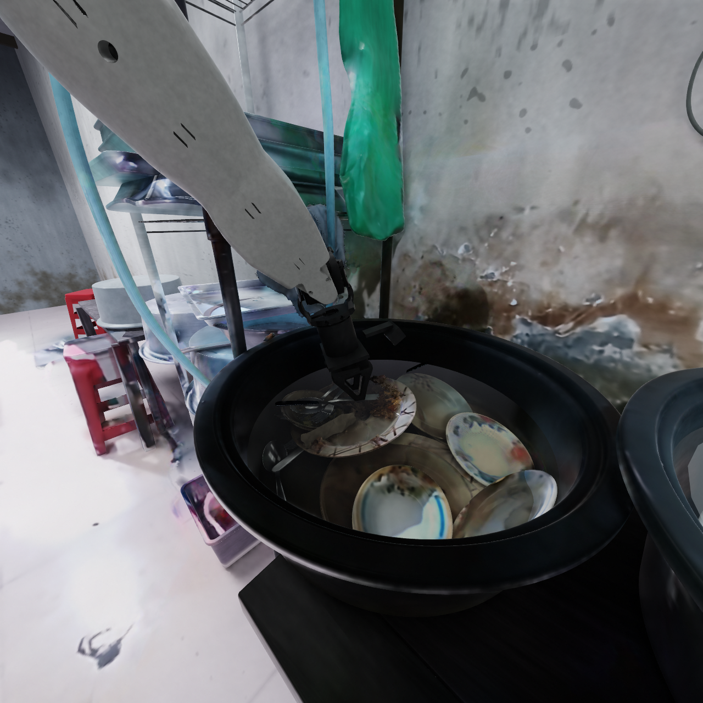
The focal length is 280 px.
**Question:** Estimate the distance that separates the green plastic bag at pixel column 380, row 213 and the light blue hose at pixel column 156, row 329. Measure in meters. Answer in a sentence.
**Answer:** Measured point to point, the green plastic bag at pixel column 380, row 213 and the light blue hose at pixel column 156, row 329 are 0.487 meters apart.

**Question:** the depth at the green plastic bag at pixel column 380, row 213? Measure in meters. Answer in a sentence.
**Answer:** From the viewpoint of this photo, the green plastic bag at pixel column 380, row 213 is 0.608 meters away.

**Question:** Kindly provide the distance between the large white plate at pixel column 410, row 403 and the red plastic stool at pixel column 88, row 352. Measure in meters. Answer in a sentence.
**Answer:** From the large white plate at pixel column 410, row 403 to the red plastic stool at pixel column 88, row 352 it is 1.541 meters.

**Question:** For this image, is the camera closer to the light blue hose at pixel column 156, row 329 or not, when compared with the red plastic stool at pixel column 88, row 352?
**Answer:** yes

**Question:** Give me the range from the camera to pixel column 409, row 564. Measure in meters. Tell me briefly.
**Answer:** The depth at pixel column 409, row 564 is 0.179 meters.

**Question:** Can you tell how far the large white plate at pixel column 410, row 403 is from the camera? Measure in meters. Answer in a sentence.
**Answer:** From the viewpoint of this photo, the large white plate at pixel column 410, row 403 is 0.467 meters away.

**Question:** Estimate depth: pixel column 651, row 414. Measure in meters. Answer in a sentence.
**Answer:** As far as I can tell, pixel column 651, row 414 is 0.269 meters from the camera.

